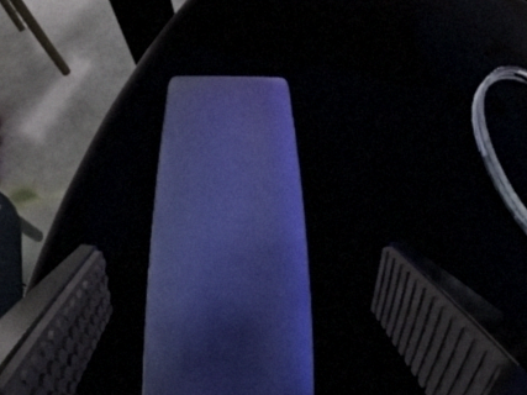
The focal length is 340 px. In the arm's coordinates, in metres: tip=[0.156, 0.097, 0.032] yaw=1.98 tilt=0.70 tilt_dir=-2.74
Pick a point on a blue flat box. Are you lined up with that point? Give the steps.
Blue flat box: pixel (203, 236)
Where the gripper would land if lowered vertically: (241, 276)
Error right in the image ≈ -0.013 m
Error up in the image ≈ 0.015 m
Image right, in the arm's axes = (cos(yaw), sin(yaw)) = (cos(1.98), sin(1.98)) = (-0.398, 0.917)
Image up, in the arm's axes = (-sin(yaw), cos(yaw)) = (-0.917, -0.398)
Move = error right × image right + error up × image up = -0.013 × (-0.398, 0.917) + 0.015 × (-0.917, -0.398) = (-0.009, -0.018) m
Target = tip + move = (0.156, 0.097) + (-0.009, -0.018) = (0.147, 0.079) m
Length of the move = √((-0.009)² + (-0.018)²) = 0.02012 m
Lined up (within 0.02 m)? 0.02012 ≥ 0.02, so no
